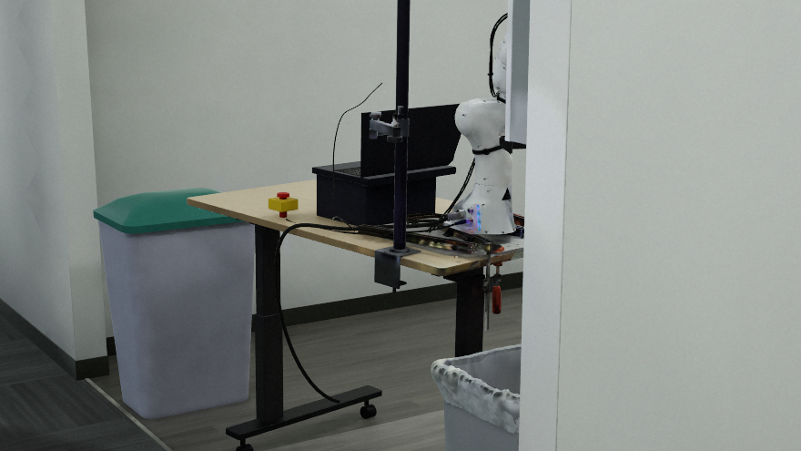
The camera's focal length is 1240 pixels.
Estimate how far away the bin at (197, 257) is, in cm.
476.9
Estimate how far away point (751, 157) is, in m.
1.924
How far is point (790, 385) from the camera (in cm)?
192.1
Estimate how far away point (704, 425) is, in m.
2.092
